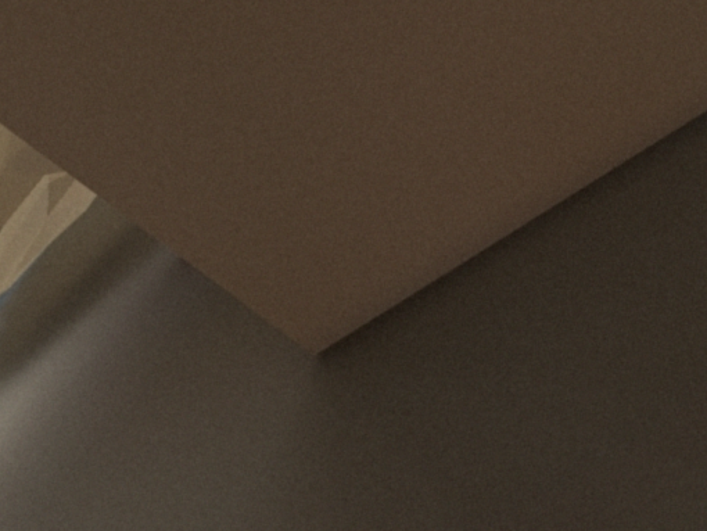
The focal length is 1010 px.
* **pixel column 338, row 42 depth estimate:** 10.7 cm
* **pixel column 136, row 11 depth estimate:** 10.4 cm
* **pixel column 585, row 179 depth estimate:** 11.8 cm
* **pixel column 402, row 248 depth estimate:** 12.5 cm
